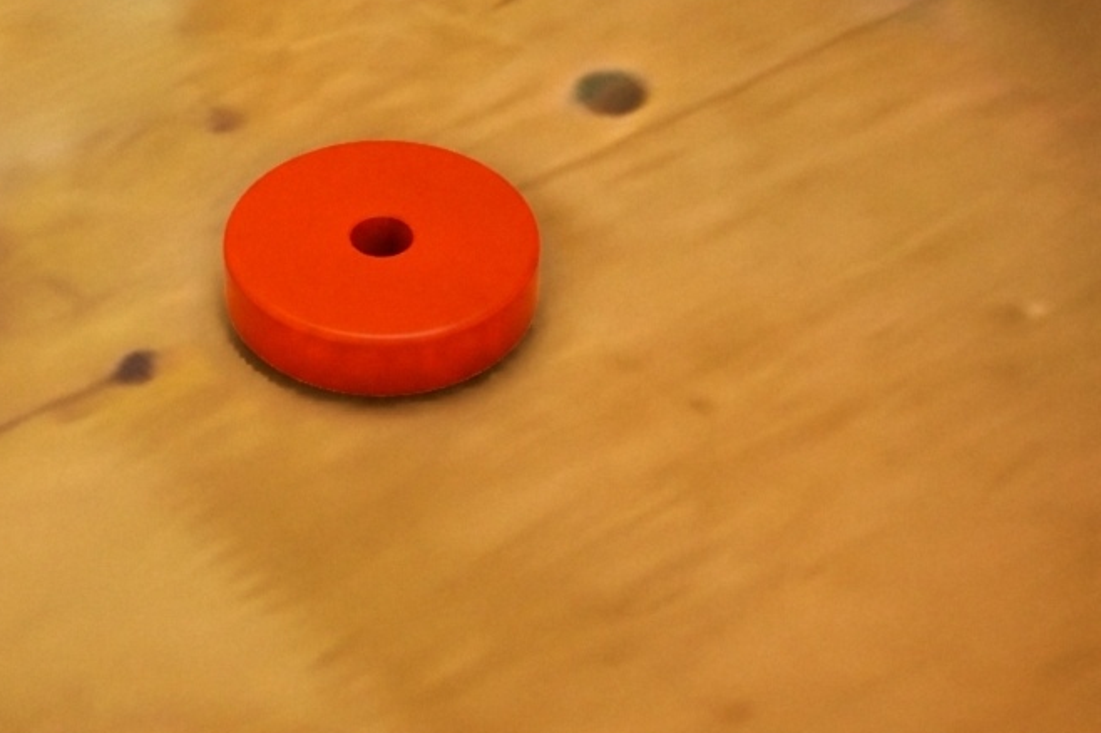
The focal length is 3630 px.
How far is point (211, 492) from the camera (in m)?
0.41
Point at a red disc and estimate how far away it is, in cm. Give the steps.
Location: (303, 263)
Endpoints: (224, 268), (540, 268)
Apparent size = 540 - 224 = 316 px
Actual size ≈ 3.7 cm
Distance = focal length · actual size / apparent size = 3630 · 3.7 / 316 = 42.5 cm
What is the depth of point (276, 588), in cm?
39.4
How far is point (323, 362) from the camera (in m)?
0.41
